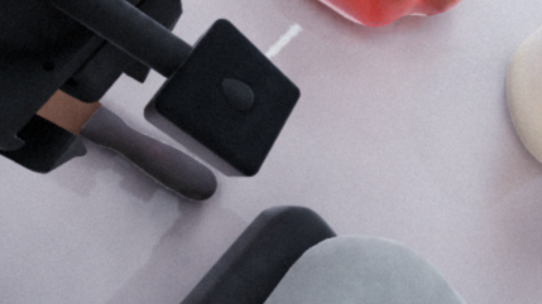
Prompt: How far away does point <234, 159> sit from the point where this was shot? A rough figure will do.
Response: 11 centimetres.

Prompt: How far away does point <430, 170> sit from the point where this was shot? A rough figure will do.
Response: 42 centimetres.

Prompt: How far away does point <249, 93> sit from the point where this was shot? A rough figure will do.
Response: 11 centimetres.

